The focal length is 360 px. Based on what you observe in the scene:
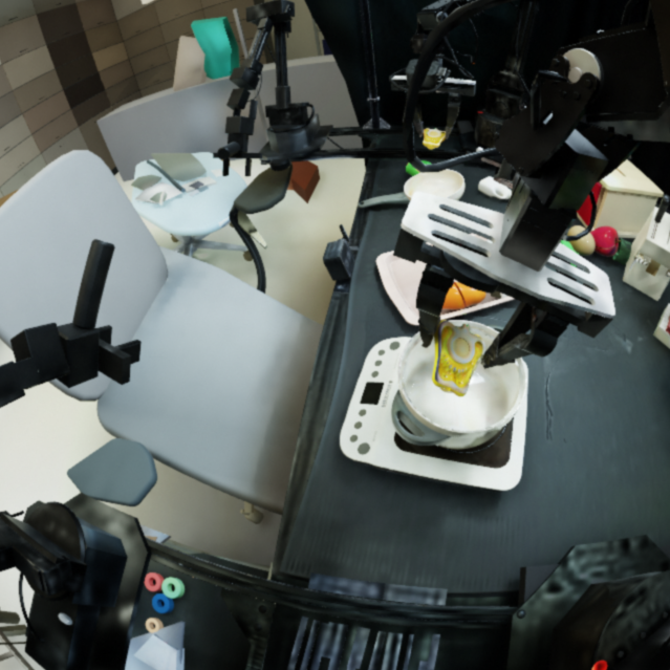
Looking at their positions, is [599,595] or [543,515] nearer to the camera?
[599,595]

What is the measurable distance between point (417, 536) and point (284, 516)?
13.2 cm

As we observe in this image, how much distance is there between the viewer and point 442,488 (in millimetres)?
323

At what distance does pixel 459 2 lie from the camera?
396mm

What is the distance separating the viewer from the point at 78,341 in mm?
262

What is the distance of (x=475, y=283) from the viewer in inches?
7.49

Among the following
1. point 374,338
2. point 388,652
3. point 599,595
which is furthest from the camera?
point 374,338

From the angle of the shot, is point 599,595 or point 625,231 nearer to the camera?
point 599,595

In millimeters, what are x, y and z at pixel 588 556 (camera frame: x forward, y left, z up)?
(221, -224, -198)

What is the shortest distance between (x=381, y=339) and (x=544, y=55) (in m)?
0.888

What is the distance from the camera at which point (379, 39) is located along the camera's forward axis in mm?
686

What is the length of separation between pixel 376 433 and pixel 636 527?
1.020ft

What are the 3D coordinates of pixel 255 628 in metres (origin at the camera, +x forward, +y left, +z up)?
(0.251, 0.075, -0.272)

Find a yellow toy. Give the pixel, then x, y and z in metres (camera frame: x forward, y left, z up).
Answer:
[448, 363], at (0.274, -0.089, -0.022)

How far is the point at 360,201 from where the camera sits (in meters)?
0.659

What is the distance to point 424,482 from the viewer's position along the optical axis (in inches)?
12.97

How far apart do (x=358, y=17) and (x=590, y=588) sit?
1118 millimetres

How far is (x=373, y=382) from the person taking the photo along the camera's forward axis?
37.8cm
